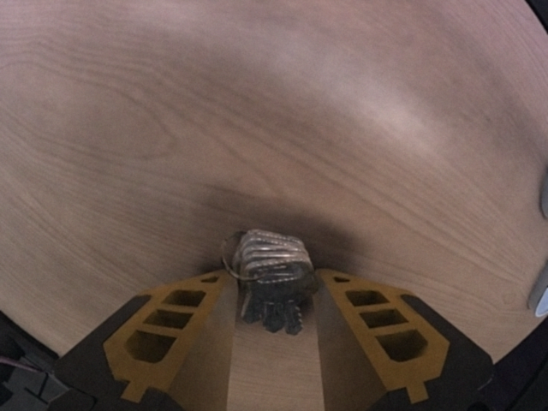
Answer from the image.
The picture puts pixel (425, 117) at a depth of 6.3 cm.
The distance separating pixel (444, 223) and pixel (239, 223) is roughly 8.0 cm.
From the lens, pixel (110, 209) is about 7.8 cm away.
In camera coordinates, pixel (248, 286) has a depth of 8.0 cm.
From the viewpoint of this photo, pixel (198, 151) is 6.9 cm away.
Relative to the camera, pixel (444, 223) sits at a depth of 8.1 cm.
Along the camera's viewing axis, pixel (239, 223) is 8.0 cm out.
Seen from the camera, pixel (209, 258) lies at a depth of 8.8 cm.
